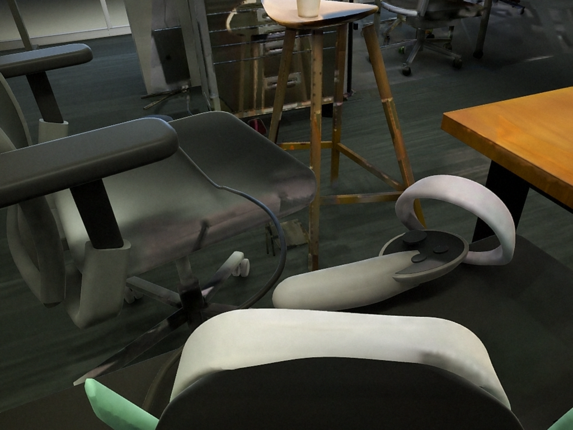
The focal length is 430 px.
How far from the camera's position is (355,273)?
322 mm

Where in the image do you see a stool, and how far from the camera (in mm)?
(290, 17), 1299 mm

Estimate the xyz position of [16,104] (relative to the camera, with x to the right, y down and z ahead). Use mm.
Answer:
(-558, -228, 896)

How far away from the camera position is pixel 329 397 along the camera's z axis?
162mm

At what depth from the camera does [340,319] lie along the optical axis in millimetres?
210

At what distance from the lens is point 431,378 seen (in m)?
0.17

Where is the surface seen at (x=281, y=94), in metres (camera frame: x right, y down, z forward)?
(-0.019, -0.421, 1.515)

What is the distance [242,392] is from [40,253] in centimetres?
56.5

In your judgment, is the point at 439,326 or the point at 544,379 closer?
the point at 439,326

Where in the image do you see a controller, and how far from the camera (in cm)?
(373, 278), 32.0 cm

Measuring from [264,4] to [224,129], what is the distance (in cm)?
63.8

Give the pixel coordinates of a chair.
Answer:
[67,200]

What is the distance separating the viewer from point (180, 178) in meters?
0.86

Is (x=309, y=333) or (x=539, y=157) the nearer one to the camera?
(x=309, y=333)

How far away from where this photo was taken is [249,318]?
0.21m

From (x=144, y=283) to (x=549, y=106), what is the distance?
3.591 ft

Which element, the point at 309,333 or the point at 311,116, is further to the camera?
the point at 311,116

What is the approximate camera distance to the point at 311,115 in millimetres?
1292

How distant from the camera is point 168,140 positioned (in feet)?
1.77

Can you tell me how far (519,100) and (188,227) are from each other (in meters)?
0.57
